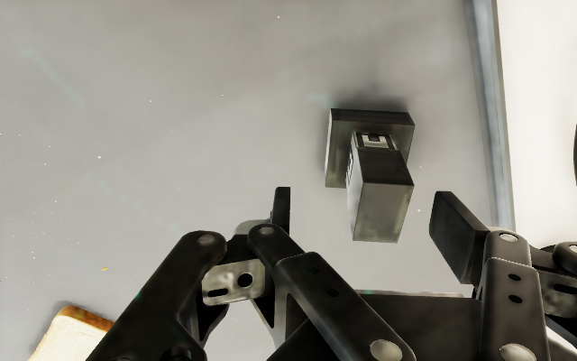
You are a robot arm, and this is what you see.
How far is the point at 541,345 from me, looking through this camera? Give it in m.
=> 0.074 meters
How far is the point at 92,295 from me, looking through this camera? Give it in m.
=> 0.297 meters
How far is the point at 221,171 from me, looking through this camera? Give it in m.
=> 0.223 meters
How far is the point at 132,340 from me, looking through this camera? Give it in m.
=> 0.077 meters
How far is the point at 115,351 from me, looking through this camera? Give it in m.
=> 0.075 meters
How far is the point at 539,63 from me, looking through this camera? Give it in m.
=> 0.182 meters
